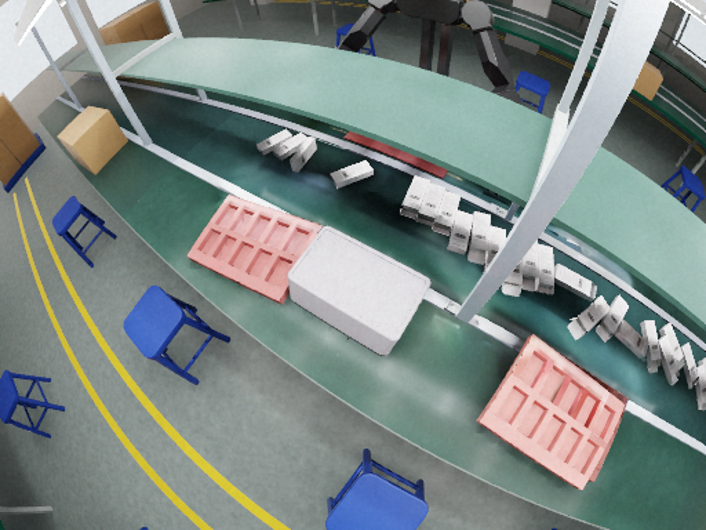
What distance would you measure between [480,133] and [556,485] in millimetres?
988

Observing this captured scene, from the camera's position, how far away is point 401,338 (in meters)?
0.890

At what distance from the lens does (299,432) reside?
144.0 cm

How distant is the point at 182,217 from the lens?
3.814 ft

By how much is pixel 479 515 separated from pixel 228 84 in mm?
2108

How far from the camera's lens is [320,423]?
57.52 inches

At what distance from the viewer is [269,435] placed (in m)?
1.435

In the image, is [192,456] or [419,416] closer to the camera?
[419,416]

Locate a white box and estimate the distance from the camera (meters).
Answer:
(462, 222), 1.037 meters

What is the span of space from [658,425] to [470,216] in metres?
1.076

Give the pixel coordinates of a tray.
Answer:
(246, 256)

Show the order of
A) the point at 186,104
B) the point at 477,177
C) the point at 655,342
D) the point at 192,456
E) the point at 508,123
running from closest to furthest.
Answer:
the point at 477,177 → the point at 508,123 → the point at 655,342 → the point at 192,456 → the point at 186,104

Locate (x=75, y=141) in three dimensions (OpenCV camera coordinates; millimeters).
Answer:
(-1549, -688, 1180)

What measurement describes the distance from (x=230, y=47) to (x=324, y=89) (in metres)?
0.601

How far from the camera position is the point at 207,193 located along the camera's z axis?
1.212 metres

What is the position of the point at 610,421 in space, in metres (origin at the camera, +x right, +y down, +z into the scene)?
(0.760, 0.463, 0.632)

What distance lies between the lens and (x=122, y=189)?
1297 millimetres

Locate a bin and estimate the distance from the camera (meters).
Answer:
[353, 298], 0.839 meters

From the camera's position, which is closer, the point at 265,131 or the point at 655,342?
the point at 655,342

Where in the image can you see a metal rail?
(479, 202)

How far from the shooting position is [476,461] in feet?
2.312
